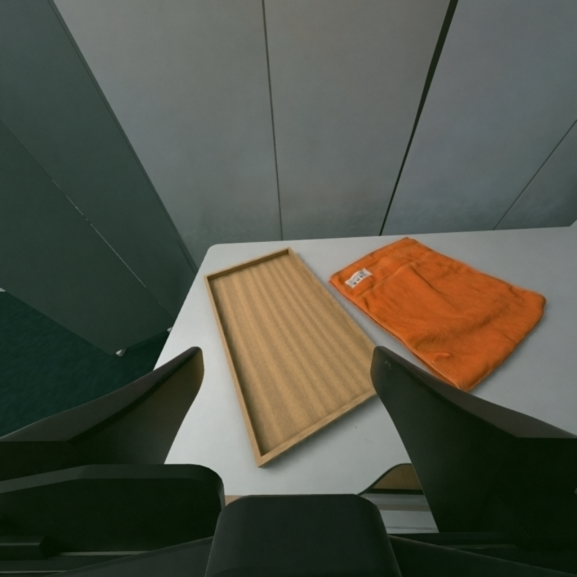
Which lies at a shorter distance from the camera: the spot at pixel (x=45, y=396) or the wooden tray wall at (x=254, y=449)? The wooden tray wall at (x=254, y=449)
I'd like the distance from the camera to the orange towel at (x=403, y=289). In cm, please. About 49.1 cm
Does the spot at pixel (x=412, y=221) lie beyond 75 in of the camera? No
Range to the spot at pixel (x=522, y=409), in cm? About 32.0 cm
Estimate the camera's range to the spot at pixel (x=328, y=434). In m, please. About 0.312 m
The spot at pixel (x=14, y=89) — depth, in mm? About 511 mm
